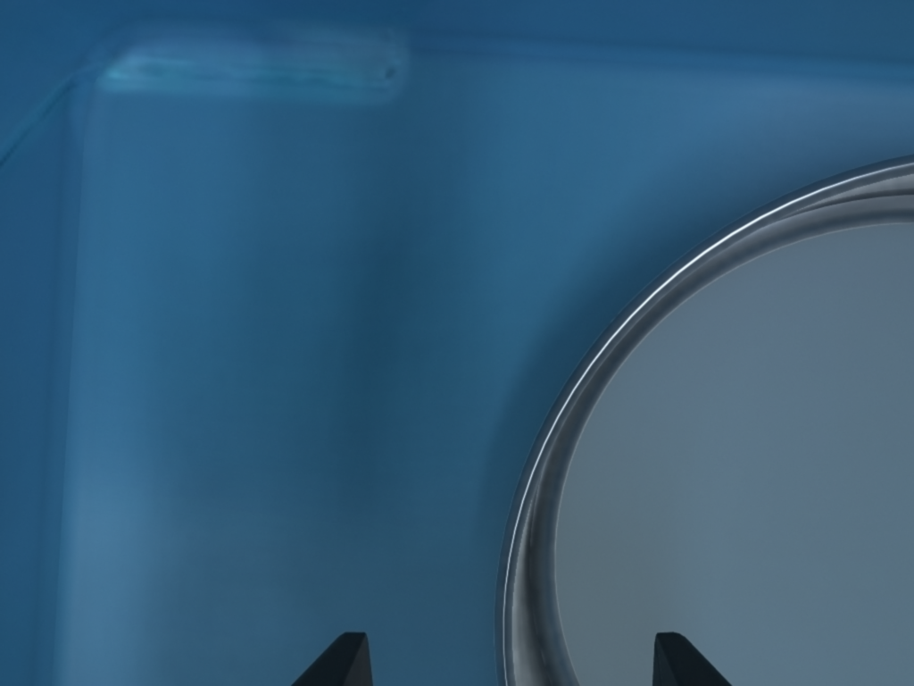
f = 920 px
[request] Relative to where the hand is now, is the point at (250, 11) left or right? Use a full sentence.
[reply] Relative to my fingers, the point at (250, 11) is on my left.
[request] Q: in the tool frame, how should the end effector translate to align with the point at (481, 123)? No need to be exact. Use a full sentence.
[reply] For the TCP to aim directly at the point at (481, 123), the required in-plane correction is 1 centimeter to the left and 5 centimeters up.
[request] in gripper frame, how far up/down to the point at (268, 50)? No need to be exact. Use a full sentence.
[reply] In the end effector's frame, the vertical correction needed to align with the point at (268, 50) is 6 centimeters up.
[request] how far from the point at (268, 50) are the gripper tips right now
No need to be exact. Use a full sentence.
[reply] From the fingertips, the distance to the point at (268, 50) comes to 13 centimeters.
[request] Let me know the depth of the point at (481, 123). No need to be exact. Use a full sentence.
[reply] In camera coordinates, the point at (481, 123) has a depth of 18 centimeters.
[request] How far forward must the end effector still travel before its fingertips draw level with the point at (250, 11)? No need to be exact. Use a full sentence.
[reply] Measured along the approach axis, the fingertips are short of the point at (250, 11) by 9 centimeters.
